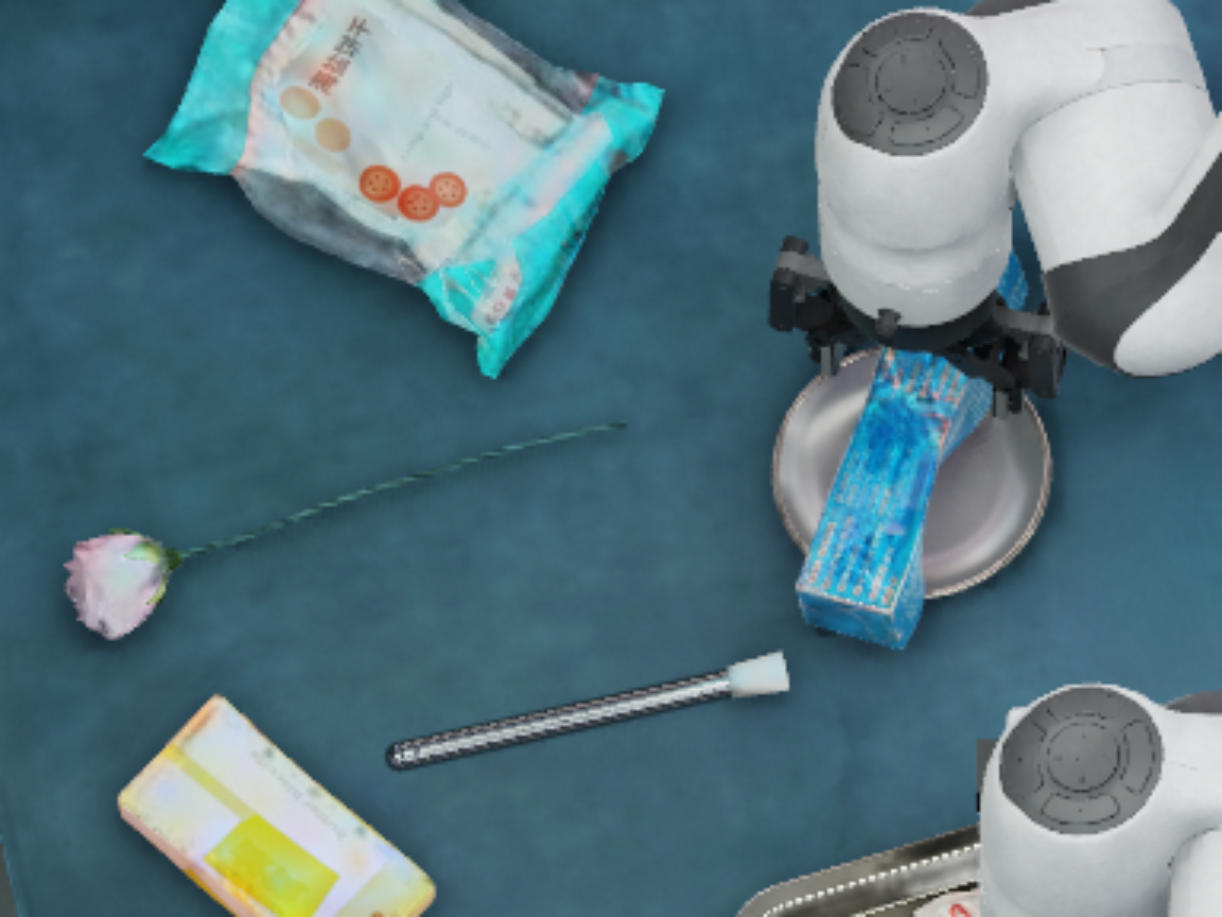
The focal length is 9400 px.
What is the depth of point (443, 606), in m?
4.559
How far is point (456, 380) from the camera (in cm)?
460.3
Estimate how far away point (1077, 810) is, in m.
4.010
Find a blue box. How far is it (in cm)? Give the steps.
Pixel: (895, 434)
Opposite edges: (834, 476), (929, 508)
Size in pixels = sqrt((929 - 834)^2 + (508 - 476)^2) = 100 px
True size ≈ 5.0 cm
Distance from the camera = focal length * true size / size in pixels = 9400 * 5.0 / 100 = 470.0 cm
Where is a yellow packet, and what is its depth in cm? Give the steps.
Pixel: (297, 864)
Opposite edges: (225, 907), (327, 789)
Size in pixels = sqrt((327 - 225)^2 + (907 - 789)^2) = 156 px
True size ≈ 7.4 cm
Distance from the camera = focal length * true size / size in pixels = 9400 * 7.4 / 156 = 445.9 cm
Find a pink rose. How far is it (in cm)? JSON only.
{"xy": [109, 571], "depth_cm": 451.4}
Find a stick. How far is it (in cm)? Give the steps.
Pixel: (440, 746)
Opposite edges: (385, 759), (728, 683)
Size in pixels = sqrt((728 - 385)^2 + (759 - 683)^2) = 351 px
True size ≈ 16.9 cm
Distance from the camera = focal length * true size / size in pixels = 9400 * 16.9 / 351 = 452.6 cm
